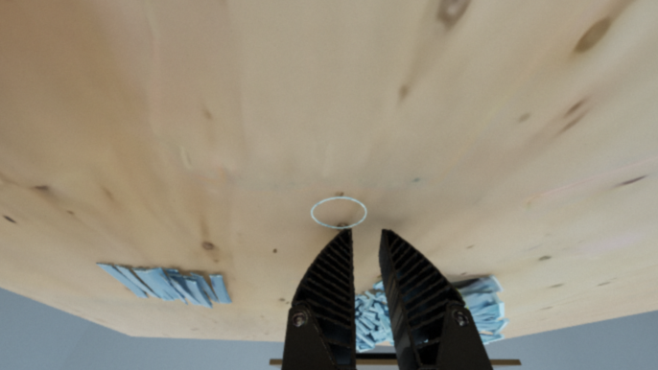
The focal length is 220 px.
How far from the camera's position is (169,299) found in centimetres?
24.6

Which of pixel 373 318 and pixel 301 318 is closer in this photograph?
pixel 301 318

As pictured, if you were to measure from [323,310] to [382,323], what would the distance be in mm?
135

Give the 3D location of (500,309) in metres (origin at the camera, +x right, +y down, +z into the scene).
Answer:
(0.148, 0.108, 0.174)

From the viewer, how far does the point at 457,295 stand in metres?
0.084

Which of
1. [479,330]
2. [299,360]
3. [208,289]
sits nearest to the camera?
[299,360]

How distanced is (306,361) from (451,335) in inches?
2.06

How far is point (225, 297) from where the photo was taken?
0.788 feet

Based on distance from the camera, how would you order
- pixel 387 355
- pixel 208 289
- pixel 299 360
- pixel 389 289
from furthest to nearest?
pixel 387 355 → pixel 208 289 → pixel 389 289 → pixel 299 360

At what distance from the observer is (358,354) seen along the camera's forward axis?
151.7 cm

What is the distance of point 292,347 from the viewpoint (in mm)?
73

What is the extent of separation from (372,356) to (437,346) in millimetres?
1894

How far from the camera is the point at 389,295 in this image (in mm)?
102

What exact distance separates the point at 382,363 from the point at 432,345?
60.63 inches

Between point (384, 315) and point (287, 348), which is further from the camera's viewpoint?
point (384, 315)

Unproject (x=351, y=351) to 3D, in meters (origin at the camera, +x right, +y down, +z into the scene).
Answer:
(0.008, 0.057, 0.071)

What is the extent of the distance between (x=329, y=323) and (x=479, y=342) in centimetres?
5.4

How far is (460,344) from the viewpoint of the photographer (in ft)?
0.234

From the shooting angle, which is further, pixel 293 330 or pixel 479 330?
pixel 479 330

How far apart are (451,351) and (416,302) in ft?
0.067

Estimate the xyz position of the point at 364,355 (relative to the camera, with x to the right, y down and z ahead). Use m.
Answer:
(0.266, 1.258, 1.511)

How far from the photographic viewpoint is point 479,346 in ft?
0.231

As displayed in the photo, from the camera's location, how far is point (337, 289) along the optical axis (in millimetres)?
90
